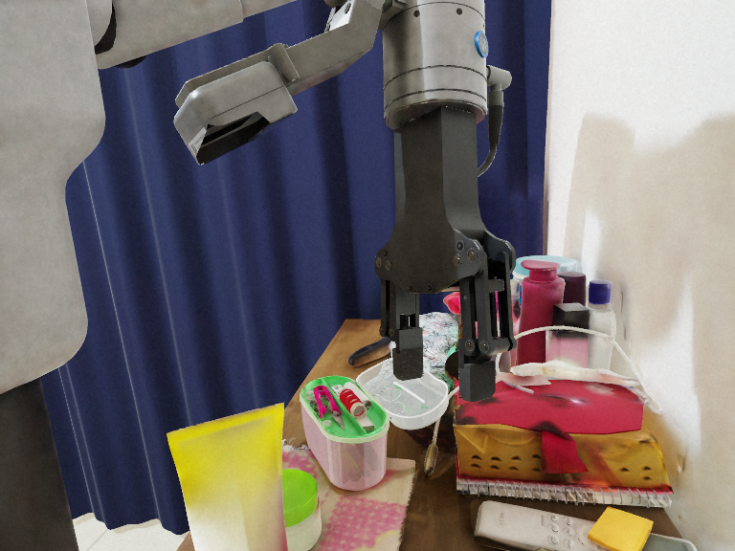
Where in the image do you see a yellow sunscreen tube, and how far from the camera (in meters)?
(233, 507), 0.296 meters

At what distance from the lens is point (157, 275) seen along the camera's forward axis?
4.154 feet

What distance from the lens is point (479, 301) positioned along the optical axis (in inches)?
8.49

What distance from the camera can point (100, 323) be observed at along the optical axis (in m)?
1.318

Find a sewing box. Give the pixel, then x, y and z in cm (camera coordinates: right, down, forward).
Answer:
(342, 468), at (-2.6, 20.1, 47.5)

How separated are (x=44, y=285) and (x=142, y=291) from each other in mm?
998

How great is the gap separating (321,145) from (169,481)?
3.540 feet

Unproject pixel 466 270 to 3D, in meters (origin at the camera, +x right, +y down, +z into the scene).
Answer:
(0.048, -0.003, 0.219)

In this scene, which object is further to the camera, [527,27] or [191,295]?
[191,295]

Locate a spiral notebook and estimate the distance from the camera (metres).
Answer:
(517, 489), 0.463 metres

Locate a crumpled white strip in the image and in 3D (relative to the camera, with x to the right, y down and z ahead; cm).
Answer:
(567, 370), at (24.2, 11.5, 55.1)

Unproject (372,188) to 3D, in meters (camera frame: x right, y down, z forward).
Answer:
(0.012, -0.203, 1.070)

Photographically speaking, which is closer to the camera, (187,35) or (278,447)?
(278,447)

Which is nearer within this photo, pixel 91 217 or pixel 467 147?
pixel 467 147

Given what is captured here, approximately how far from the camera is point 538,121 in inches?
39.25

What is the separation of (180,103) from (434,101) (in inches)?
4.75

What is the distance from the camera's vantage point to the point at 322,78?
0.756 feet

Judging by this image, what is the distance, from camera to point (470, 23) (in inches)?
9.20

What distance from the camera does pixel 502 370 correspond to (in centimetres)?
69.8

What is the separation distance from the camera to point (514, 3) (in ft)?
3.095

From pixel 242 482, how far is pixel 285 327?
907 mm
